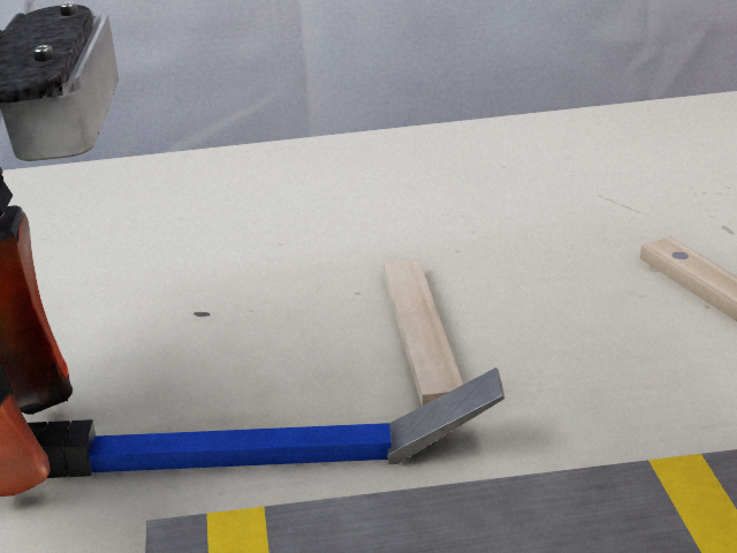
Prompt: Can you estimate how far the surface at 469,301 is from the surface at 675,546? No need to be exact.
Response: 20 cm.

Prompt: Which is closer to the camera if you compare the surface at 675,546 and the surface at 469,301?
Response: The surface at 675,546.

Prompt: Check: the plain wooden stick located at 439,378 nearer than 20 cm to camera? Return a boolean.
Response: False

Prompt: What's the 3D distance the plain wooden stick located at 439,378 to the surface at 198,436? No need to be exact.
Response: 10 cm.

Prompt: How far off is the surface at 724,141 from whoever took this picture? No need to be exact.
Response: 67 cm.

Prompt: Compute the depth of the surface at 713,245 in camera coordinates. No need to be exact.
Response: 56 cm.

Prompt: Along the viewing direction, how far away is the surface at 551,292? No need to be exact.
Response: 53 cm.

Prompt: How long would a straight line from the surface at 396,384 to the surface at 724,141 be? No need to be exact.
Response: 31 cm.

